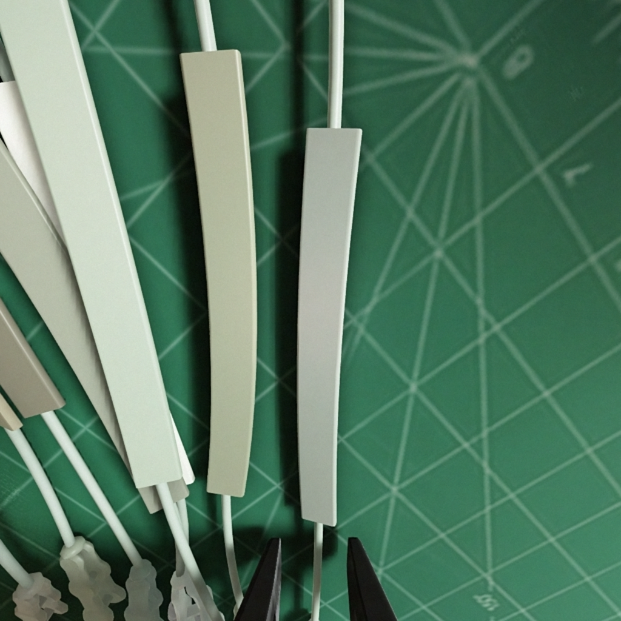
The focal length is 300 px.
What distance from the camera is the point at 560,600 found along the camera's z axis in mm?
106

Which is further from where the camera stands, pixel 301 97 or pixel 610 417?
pixel 610 417

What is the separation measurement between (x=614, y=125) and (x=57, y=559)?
0.633 feet

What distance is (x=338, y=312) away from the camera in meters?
0.06

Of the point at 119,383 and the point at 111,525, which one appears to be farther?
the point at 111,525

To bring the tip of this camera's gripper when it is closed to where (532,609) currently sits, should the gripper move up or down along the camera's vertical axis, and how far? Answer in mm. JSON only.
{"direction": "down", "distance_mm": 35}

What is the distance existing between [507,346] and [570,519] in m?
0.07

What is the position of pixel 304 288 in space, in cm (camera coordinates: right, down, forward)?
(-0.1, -0.5, 6.4)

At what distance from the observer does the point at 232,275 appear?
61 mm

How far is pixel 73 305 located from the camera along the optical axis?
0.206ft

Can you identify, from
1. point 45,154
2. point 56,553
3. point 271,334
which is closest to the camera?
point 45,154

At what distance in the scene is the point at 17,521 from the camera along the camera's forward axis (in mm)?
94

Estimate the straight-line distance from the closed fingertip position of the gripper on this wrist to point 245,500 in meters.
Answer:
0.03

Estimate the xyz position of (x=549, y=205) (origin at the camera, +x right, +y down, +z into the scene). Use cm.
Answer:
(5.2, -2.3, 6.5)

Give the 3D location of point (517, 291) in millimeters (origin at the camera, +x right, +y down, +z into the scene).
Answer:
(49, -5, 71)

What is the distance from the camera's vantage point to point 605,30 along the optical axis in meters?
0.06

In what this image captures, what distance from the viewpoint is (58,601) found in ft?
0.33

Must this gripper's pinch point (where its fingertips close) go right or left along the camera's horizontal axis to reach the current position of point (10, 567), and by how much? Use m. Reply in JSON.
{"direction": "left", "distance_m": 0.080}

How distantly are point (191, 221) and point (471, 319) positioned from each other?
0.228 feet

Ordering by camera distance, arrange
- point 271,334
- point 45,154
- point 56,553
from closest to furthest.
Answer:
1. point 45,154
2. point 271,334
3. point 56,553

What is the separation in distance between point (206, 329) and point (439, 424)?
0.07 m

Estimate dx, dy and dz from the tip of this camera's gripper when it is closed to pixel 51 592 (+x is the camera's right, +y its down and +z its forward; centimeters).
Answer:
(-8.3, 1.6, 0.3)

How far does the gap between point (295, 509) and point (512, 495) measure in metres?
0.07

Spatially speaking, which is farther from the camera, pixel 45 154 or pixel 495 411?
pixel 495 411

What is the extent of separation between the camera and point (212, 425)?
7.3 centimetres

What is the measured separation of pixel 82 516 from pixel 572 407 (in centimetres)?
14.8

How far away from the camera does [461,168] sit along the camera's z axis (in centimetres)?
6.3
